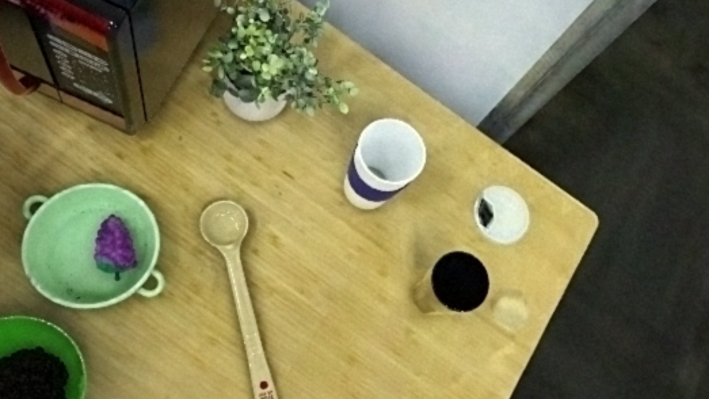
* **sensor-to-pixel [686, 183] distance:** 208.4 centimetres.
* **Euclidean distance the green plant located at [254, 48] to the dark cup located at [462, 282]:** 41.1 centimetres.
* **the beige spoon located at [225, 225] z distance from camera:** 93.8 centimetres.
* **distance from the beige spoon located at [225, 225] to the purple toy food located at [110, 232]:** 14.5 centimetres.
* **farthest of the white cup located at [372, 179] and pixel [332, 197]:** Pixel [332, 197].
